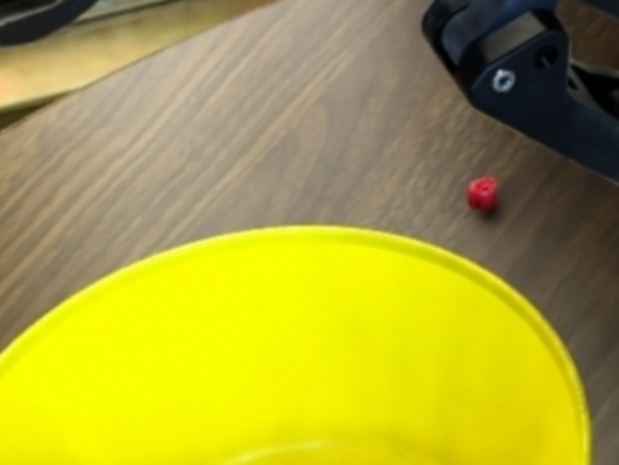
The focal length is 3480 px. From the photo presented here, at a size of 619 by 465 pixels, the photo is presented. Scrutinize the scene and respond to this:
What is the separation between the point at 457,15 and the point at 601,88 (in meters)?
0.05

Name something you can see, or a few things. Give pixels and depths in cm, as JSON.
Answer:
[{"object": "yellow bowl", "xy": [268, 457], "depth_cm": 95.7}]

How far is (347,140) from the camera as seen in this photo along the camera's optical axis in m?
1.05

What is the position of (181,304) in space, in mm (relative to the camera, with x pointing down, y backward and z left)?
(20, -941, 35)

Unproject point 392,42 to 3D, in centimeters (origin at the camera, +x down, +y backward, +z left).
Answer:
(-5.9, -107.7, -2.6)

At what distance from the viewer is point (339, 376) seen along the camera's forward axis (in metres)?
0.95

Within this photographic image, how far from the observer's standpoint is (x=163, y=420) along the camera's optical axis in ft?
3.11

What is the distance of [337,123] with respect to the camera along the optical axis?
105.6cm

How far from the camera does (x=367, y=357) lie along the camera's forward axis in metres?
0.94

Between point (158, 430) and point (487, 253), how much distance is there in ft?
0.39

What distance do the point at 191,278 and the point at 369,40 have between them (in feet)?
0.54

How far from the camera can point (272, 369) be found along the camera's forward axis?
0.95 metres

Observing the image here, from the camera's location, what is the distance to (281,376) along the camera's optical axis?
0.95 metres

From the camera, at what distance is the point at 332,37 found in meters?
1.08
